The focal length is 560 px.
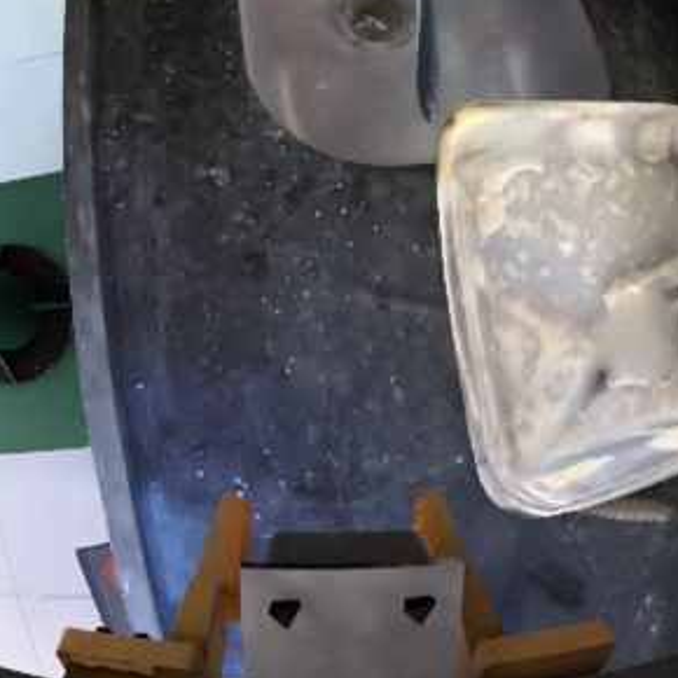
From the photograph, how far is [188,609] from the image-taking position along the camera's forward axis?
0.356 ft

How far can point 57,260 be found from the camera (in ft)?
2.95

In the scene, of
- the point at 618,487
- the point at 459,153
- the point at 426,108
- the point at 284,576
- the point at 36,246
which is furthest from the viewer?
the point at 36,246

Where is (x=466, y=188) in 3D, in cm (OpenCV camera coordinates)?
(7.2, -8.3, 30.2)

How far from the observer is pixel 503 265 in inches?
11.89

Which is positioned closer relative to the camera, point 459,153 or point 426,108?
point 459,153

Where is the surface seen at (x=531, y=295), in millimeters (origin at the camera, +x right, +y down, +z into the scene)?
(109, -23, 305)

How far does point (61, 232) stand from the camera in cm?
90.2

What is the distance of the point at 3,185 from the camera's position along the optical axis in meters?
0.89

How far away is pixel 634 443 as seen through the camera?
31.1cm

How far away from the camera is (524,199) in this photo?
0.31 meters

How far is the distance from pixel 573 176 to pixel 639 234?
58 millimetres

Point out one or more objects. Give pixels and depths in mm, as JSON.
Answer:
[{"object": "rectangular clear dish", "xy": [545, 274], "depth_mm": 307}]

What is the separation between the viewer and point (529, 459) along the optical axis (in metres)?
0.30

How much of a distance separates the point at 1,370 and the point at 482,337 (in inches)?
34.76

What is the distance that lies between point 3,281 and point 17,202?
0.739 feet

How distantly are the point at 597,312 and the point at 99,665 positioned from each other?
0.31 metres

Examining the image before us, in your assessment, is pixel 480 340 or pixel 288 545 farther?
pixel 480 340
